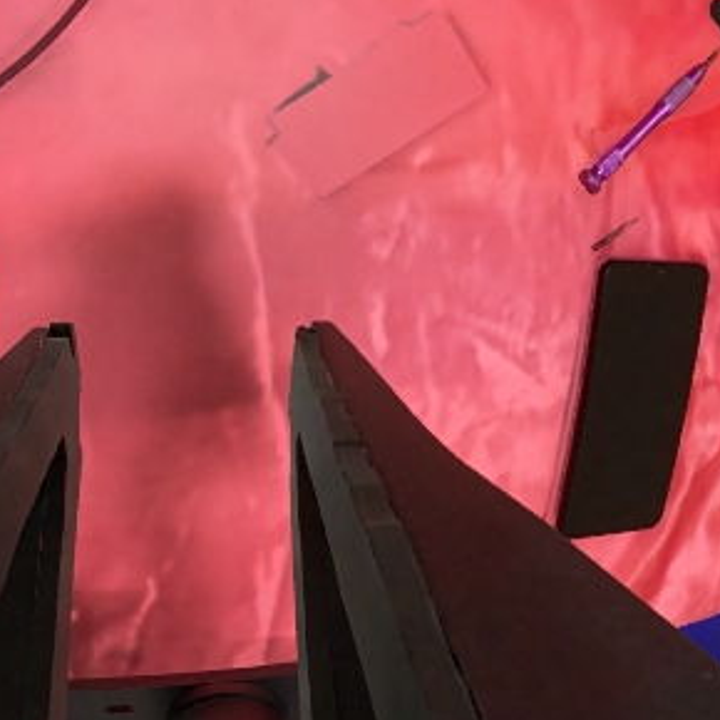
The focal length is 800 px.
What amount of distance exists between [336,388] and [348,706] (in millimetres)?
35

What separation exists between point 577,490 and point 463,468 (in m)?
0.39

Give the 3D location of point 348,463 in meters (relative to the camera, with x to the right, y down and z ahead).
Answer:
(-0.001, 0.008, 0.064)

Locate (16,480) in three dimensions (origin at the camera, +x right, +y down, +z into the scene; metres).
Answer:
(-0.029, 0.011, 0.064)

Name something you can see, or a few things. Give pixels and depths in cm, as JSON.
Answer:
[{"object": "black phone", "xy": [602, 460], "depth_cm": 43.4}, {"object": "purple screwdriver", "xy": [666, 108], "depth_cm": 38.9}]

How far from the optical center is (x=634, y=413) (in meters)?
0.43

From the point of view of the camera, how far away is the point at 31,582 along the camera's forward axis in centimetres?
8.1

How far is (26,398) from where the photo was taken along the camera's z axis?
0.235 feet

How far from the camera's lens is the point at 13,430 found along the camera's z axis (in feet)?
0.21

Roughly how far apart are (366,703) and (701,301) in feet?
1.30

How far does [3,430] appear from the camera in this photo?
65mm

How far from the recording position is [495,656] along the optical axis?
0.04 meters

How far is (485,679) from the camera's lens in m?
0.04

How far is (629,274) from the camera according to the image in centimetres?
40.5
